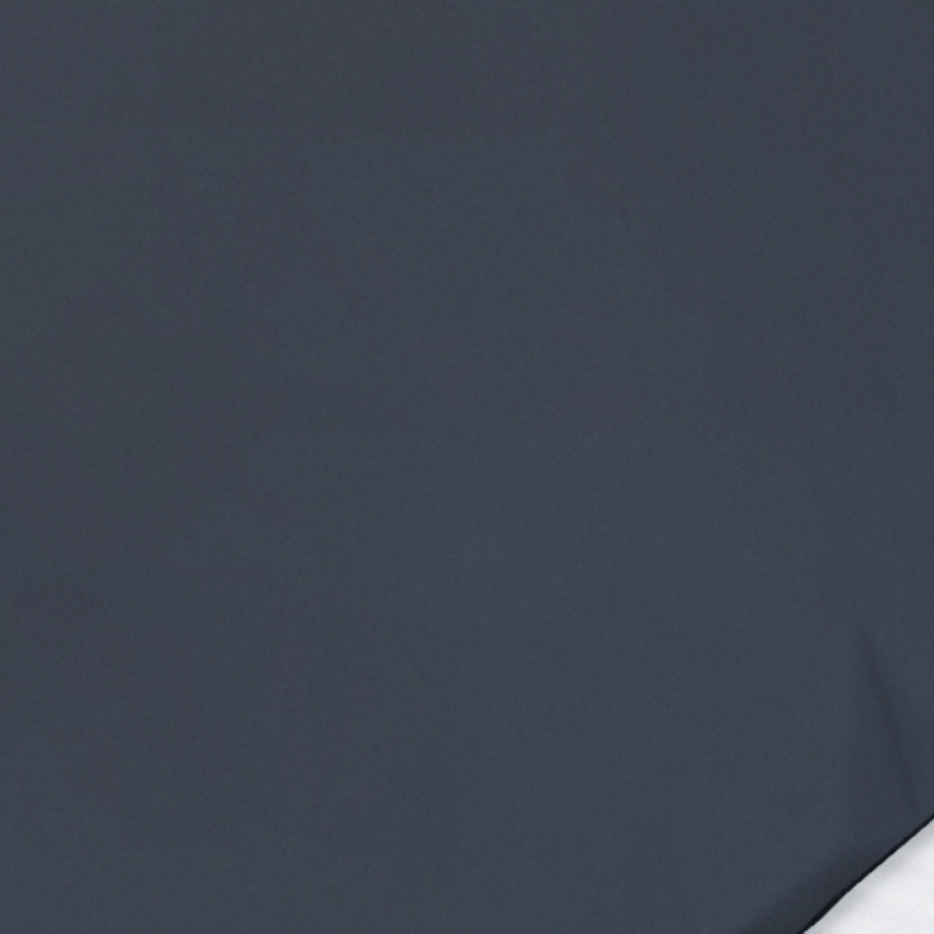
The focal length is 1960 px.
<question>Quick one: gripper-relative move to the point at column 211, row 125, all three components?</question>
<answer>Left by 34 mm, then up by 9 mm, then forward by 130 mm</answer>
